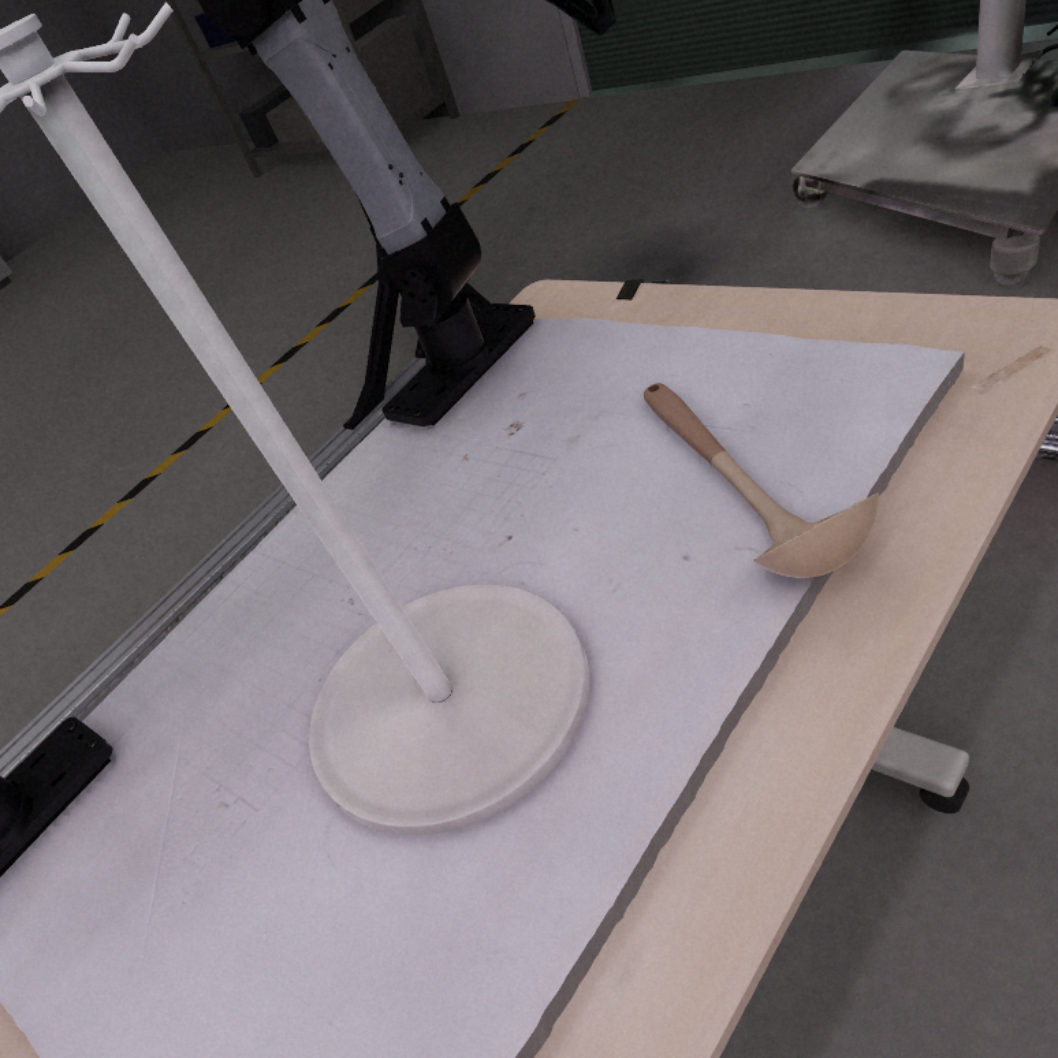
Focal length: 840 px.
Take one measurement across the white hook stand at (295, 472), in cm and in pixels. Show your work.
True span ≈ 44.6 cm
Edge pixels: (2, 28), (514, 802)
Span in the image = √((514 − 2)² + (802 − 28)²) = 928 px
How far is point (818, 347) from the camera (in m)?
0.734
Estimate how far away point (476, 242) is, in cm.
81.8
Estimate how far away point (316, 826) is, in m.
0.580
